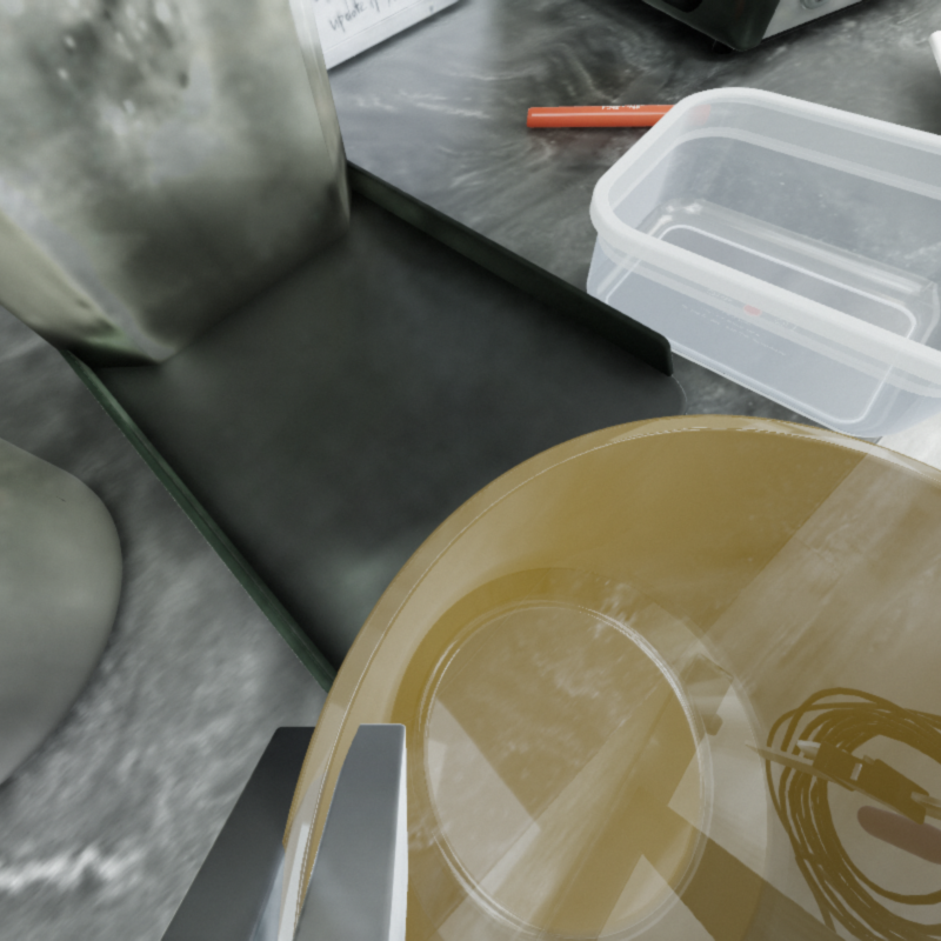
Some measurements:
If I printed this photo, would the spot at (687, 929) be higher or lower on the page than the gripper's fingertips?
lower

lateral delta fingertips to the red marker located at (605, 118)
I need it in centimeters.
14.7 centimeters right

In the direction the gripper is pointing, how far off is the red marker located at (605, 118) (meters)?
0.254 meters

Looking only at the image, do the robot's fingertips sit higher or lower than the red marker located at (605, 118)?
lower

